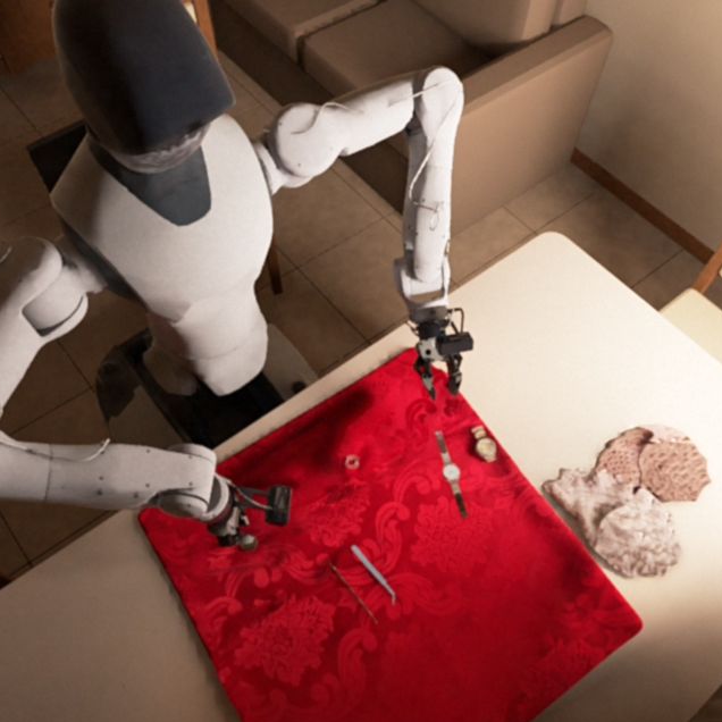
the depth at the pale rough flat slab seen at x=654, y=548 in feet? 4.2ft
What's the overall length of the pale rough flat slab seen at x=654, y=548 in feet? 0.9ft
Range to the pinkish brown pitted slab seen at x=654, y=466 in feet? 4.5ft
